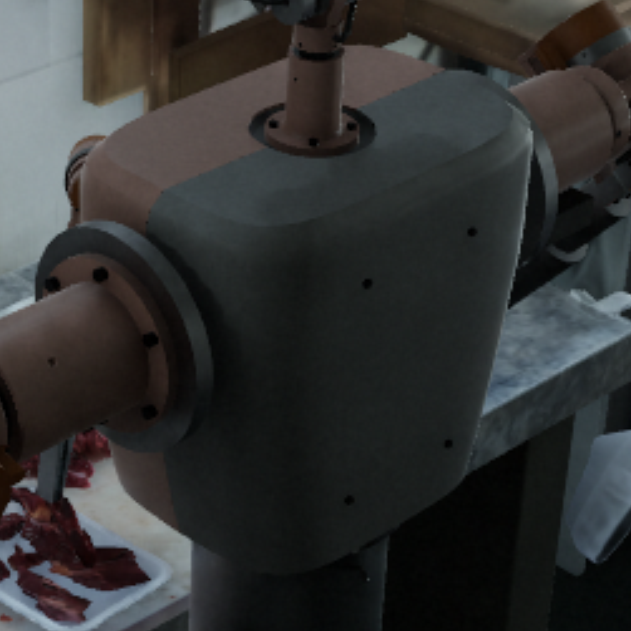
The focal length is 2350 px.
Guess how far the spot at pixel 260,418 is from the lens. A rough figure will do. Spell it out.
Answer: one hundred sixty-three centimetres
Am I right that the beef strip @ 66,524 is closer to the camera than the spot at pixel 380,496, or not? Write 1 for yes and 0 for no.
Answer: 0
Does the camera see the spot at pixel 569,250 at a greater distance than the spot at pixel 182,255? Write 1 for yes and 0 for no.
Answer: 1
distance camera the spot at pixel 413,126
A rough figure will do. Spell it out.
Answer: one hundred seventy centimetres
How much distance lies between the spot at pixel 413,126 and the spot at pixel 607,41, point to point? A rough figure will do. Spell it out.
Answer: thirty-two centimetres
